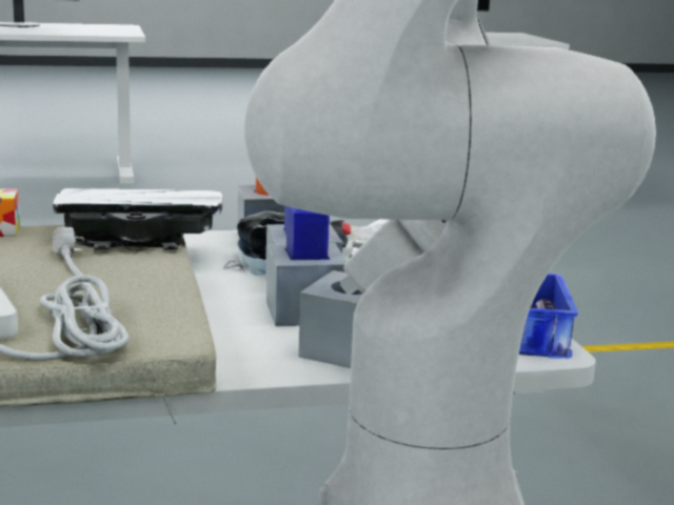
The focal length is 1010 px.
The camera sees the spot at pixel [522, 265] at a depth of 0.61m.
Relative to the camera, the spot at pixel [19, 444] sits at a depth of 2.48m.
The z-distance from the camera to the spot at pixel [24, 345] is 1.06m.
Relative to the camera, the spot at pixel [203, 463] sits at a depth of 2.43m.
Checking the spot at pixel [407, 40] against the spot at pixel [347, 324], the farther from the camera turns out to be the spot at pixel [347, 324].
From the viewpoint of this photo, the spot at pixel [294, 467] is 2.43m away.
